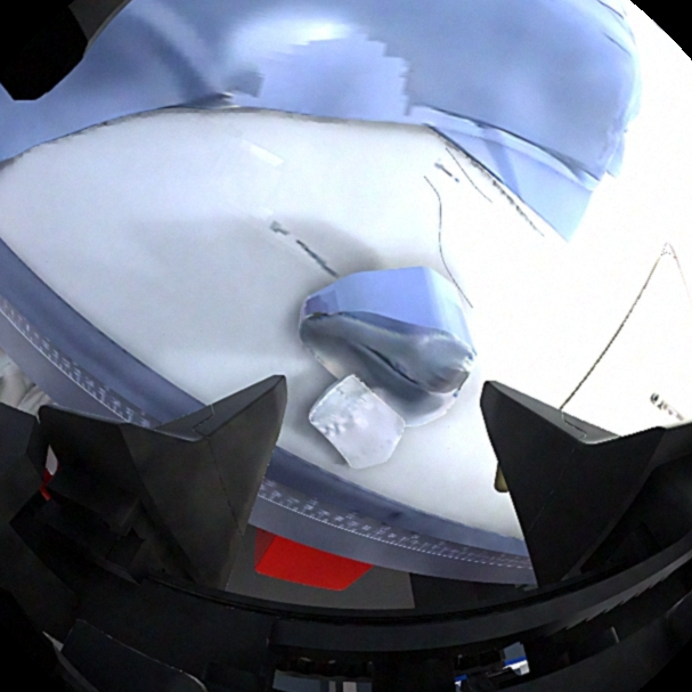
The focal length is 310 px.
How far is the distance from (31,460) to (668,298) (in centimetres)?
25.9

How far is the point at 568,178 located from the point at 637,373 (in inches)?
5.10

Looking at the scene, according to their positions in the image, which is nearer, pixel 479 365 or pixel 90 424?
pixel 90 424

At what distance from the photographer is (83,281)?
0.343 ft

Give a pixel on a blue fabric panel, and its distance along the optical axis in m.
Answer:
[548, 198], 0.095 m

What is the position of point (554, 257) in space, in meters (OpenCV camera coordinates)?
(0.088, -0.038, 0.105)

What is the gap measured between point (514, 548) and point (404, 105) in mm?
292

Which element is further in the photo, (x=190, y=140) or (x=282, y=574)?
(x=282, y=574)

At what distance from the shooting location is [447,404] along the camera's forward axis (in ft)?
0.397

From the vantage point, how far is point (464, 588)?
0.370 meters

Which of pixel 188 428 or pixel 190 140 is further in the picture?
pixel 190 140

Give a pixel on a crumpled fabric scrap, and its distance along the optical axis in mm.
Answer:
[409, 334], 93 mm

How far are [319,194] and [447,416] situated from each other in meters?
0.107

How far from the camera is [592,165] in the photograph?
83 millimetres

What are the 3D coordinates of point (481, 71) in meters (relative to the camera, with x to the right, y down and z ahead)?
(0.045, -0.093, 0.067)

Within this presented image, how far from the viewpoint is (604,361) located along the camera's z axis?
0.409ft

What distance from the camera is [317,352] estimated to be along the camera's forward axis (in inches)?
4.63

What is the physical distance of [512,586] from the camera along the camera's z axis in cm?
39.2

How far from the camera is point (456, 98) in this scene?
3.01 inches
